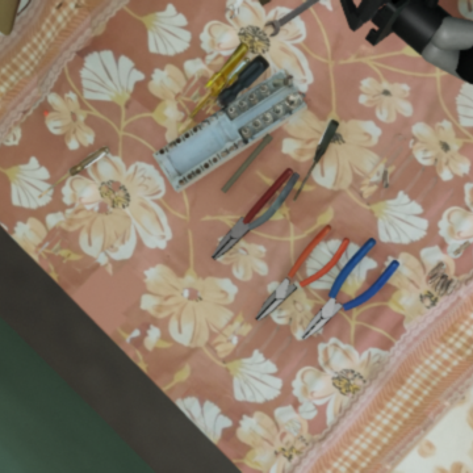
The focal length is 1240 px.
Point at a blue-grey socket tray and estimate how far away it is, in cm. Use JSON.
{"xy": [188, 162], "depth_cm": 164.7}
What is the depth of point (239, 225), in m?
1.630
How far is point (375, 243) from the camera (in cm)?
159.9
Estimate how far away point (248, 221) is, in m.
1.629
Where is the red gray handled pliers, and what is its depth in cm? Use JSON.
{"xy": [224, 245], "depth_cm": 163.1}
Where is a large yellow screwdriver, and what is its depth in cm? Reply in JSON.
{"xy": [220, 80], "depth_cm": 164.0}
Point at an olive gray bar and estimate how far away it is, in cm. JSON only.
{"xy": [250, 159], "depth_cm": 163.5}
